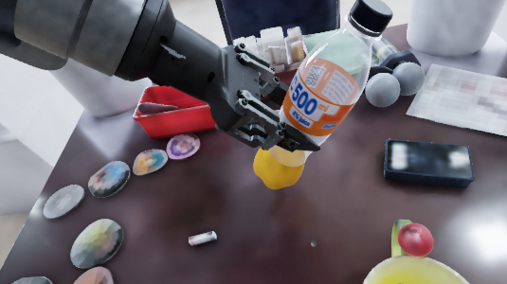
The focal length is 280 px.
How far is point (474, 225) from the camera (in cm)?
34.3
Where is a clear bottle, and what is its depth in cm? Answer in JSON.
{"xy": [310, 97], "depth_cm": 25.1}
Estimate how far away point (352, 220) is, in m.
0.371
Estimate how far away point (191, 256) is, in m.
0.373
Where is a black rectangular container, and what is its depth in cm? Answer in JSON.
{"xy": [438, 164], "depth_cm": 37.9}
